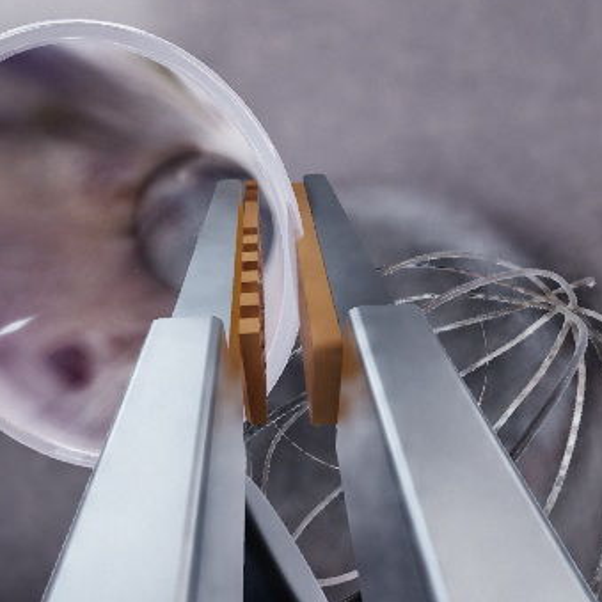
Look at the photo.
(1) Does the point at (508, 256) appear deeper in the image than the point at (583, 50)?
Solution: Yes
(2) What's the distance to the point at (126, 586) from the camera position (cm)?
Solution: 2.1 centimeters
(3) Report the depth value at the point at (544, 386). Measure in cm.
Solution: 15.8 centimeters
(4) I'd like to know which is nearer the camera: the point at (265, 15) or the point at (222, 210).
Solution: The point at (222, 210)
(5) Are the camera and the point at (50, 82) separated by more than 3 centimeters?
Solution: Yes
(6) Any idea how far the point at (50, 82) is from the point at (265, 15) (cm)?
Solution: 6.2 centimeters
